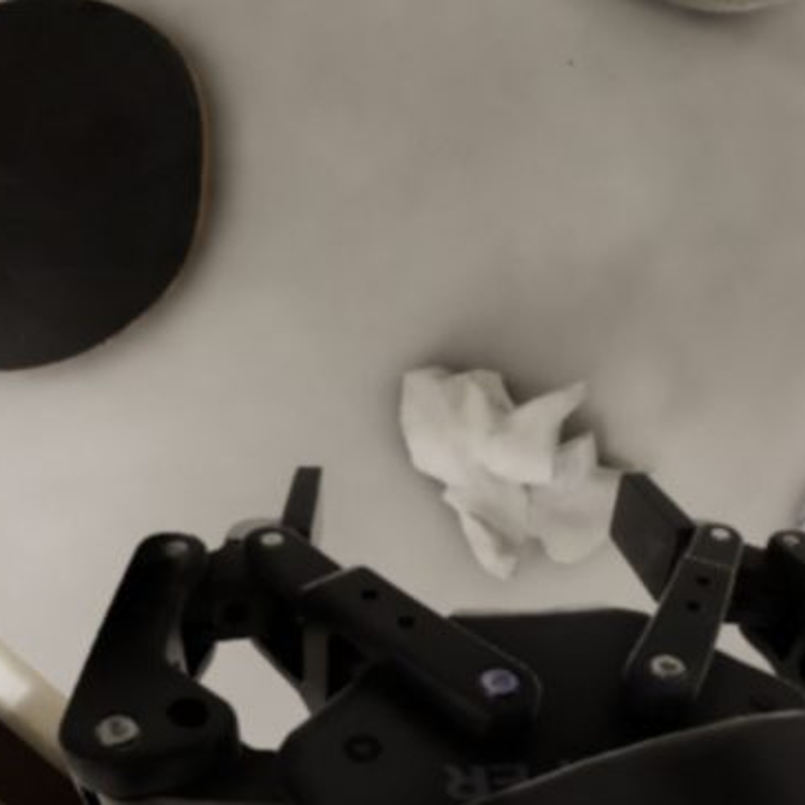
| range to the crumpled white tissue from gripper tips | 1.6 in |
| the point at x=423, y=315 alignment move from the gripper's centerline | 0.4 in left, then 1.7 in up |
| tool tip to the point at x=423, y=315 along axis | 1.8 in |
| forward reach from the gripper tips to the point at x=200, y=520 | 1.5 in |
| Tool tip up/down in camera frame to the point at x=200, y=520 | down |
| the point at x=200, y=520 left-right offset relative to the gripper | 3.8 in left |
